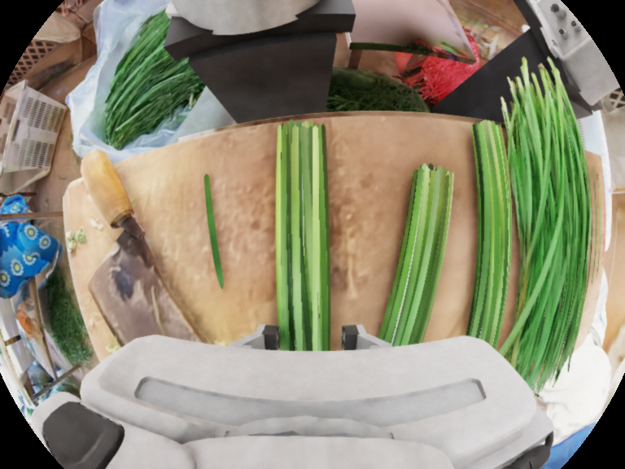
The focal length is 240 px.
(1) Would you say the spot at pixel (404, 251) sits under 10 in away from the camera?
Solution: yes
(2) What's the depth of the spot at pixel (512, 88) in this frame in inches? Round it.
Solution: 6
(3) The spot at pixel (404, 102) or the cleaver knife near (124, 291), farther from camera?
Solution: spot at pixel (404, 102)
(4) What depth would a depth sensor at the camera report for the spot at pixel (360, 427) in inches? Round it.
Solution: 2
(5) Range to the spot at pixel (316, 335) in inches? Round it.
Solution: 6
